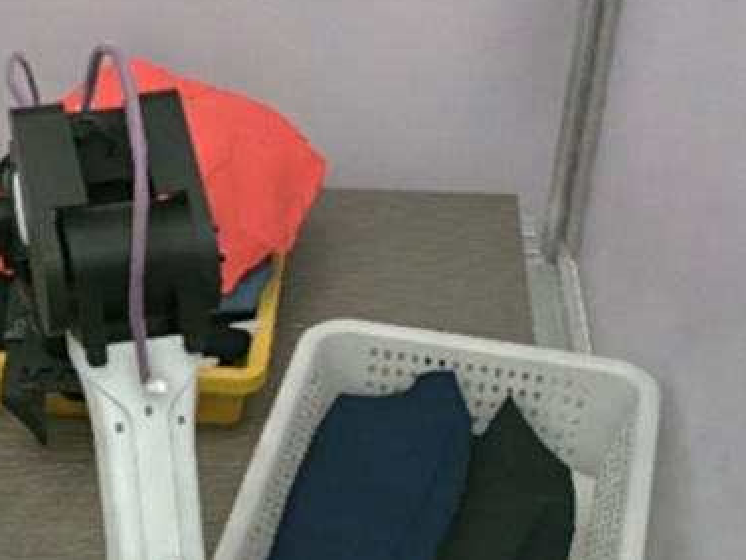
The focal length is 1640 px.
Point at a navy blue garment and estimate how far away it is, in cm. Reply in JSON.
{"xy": [369, 501], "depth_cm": 115.0}
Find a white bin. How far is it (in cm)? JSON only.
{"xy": [626, 487], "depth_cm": 111.2}
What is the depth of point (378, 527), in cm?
113.1
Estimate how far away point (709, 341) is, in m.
1.07
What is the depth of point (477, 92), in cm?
153.3
